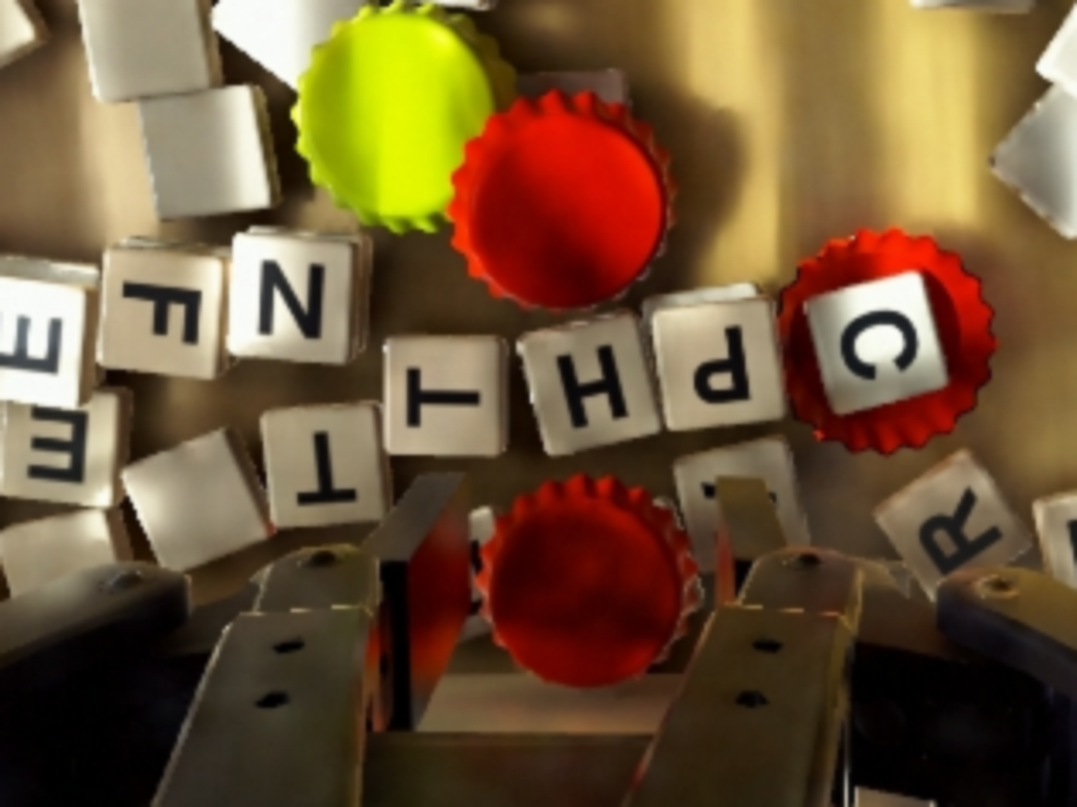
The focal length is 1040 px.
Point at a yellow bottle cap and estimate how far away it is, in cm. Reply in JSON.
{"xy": [401, 148], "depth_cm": 15.3}
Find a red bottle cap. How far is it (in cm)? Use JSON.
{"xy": [569, 606], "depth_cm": 15.9}
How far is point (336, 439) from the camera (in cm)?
16.3
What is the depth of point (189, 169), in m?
0.16
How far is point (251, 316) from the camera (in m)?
0.16
